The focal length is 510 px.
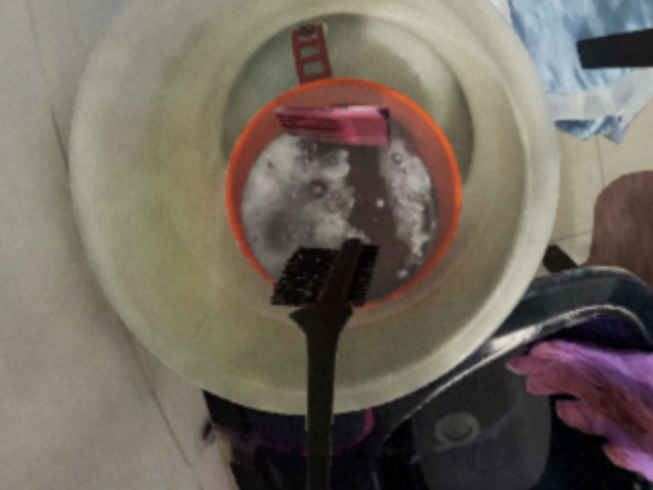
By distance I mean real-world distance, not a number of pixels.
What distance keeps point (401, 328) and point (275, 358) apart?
0.076 metres

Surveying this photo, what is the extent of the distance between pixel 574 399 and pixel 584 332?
0.339 feet

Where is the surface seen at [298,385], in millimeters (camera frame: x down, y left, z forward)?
(77, 16, 275)

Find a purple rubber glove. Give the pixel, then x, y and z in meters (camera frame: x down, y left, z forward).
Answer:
(639, 403), at (0.143, -0.273, 0.379)

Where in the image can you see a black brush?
(304,281)

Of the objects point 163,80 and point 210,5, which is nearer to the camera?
point 210,5

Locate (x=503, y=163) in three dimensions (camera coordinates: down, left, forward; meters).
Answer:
(-0.045, -0.100, 0.275)

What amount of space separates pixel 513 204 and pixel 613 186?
103.8 centimetres

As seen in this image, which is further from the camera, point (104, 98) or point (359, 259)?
point (359, 259)

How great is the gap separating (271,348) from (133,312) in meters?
0.086

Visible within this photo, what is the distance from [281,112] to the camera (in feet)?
0.848

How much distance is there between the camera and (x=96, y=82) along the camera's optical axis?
8.67 inches

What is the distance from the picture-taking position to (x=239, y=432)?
1.176 feet

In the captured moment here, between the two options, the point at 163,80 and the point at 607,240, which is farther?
the point at 607,240

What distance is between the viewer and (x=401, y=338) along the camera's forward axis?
28.8 cm

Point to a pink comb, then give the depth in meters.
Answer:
(371,118), 0.253 meters

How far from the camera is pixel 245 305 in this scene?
33.3 cm

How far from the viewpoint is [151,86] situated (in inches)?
10.43

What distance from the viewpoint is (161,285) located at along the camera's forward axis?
28.5 centimetres

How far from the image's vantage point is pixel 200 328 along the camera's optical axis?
29.0 cm
